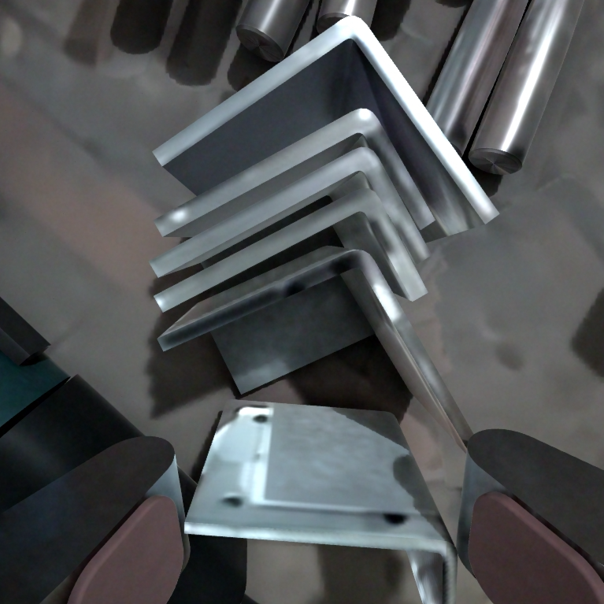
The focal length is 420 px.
**Depth check: is the point at (x=436, y=546) in front of the point at (x=601, y=587) from the camera's point of view? Reply YES or NO.**
NO

**Who's farther from the camera here, the steel angle bracket at pixel (x=282, y=476) or the point at (x=252, y=277)?**
The point at (x=252, y=277) is further away.

**What distance is the point at (x=281, y=383) from the camera at?**
Looks like 7.6 inches.

**How much more depth does the point at (x=393, y=350) have than the point at (x=214, y=144)?**
by 1.3 inches

**Give me the range from the camera to the point at (x=402, y=507).**
About 4.8 inches from the camera.

**From the point at (x=214, y=144), how far is the steel angle bracket at pixel (x=282, y=476)?**
Roughly 4.1 inches in a straight line.

